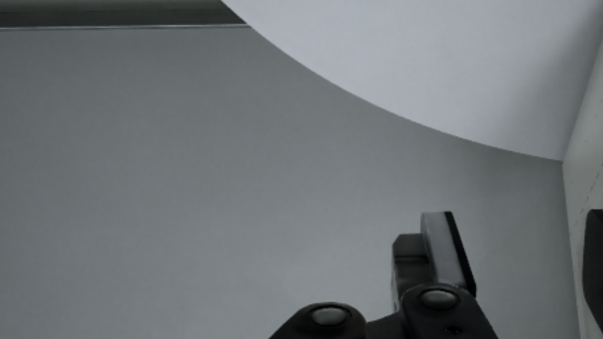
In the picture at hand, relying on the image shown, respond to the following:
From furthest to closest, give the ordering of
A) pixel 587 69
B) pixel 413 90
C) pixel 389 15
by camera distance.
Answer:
pixel 413 90 → pixel 587 69 → pixel 389 15

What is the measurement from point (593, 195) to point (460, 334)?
1.451 ft

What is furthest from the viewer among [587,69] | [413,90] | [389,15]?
[413,90]

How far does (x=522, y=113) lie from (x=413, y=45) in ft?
0.429

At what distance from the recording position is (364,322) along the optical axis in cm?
11.5

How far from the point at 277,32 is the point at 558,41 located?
179 millimetres

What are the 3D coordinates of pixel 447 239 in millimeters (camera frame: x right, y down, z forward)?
(29, 14, 146)

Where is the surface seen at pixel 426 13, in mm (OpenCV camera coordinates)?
(76, -94, 449)

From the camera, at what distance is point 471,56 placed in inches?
19.33

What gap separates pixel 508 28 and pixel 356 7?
0.097m

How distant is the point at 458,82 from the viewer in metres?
0.524

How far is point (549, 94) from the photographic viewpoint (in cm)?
53.4

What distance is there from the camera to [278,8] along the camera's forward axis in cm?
45.0

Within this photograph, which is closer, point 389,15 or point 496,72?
point 389,15

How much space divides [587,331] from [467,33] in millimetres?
256

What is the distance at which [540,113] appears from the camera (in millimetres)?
562

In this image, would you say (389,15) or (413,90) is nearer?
(389,15)

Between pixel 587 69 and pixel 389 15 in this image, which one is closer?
pixel 389 15

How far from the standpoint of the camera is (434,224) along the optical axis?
0.503 ft

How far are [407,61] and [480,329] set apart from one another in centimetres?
40.3

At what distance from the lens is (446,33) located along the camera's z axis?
468 millimetres

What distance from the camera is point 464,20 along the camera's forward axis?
453 mm

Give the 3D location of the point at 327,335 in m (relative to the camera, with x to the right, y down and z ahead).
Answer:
(0.004, 0.025, 0.111)
